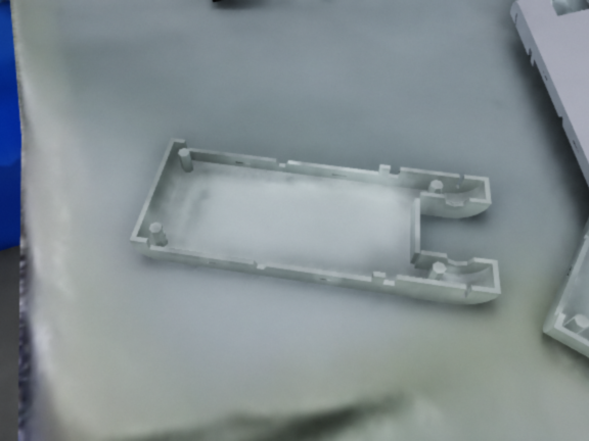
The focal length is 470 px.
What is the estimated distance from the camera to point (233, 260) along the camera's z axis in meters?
0.136

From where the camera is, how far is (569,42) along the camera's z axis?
169mm

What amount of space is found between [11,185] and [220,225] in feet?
1.084

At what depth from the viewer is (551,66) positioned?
16.5cm

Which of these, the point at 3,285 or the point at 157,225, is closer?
the point at 157,225

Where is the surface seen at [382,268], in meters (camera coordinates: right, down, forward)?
(0.026, 0.014, 0.141)

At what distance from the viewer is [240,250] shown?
0.144 meters

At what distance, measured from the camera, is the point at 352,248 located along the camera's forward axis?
145 millimetres

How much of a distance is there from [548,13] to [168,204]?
0.512ft

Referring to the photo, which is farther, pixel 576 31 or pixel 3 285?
pixel 3 285

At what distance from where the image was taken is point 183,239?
14.6cm

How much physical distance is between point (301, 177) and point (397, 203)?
0.109ft

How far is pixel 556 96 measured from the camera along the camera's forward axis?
0.160m

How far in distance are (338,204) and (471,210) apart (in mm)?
42

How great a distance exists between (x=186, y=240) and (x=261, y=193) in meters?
0.029

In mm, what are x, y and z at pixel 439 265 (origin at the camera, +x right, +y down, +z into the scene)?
(40, 13, 133)

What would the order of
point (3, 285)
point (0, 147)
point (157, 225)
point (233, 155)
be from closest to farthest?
1. point (157, 225)
2. point (233, 155)
3. point (0, 147)
4. point (3, 285)

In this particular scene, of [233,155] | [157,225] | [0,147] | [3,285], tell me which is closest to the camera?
[157,225]

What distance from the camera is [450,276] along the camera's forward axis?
0.461 feet

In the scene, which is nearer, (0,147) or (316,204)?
(316,204)

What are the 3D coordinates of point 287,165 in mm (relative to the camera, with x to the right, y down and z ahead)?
(-2, -18, 159)

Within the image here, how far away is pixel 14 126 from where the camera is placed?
1.161ft
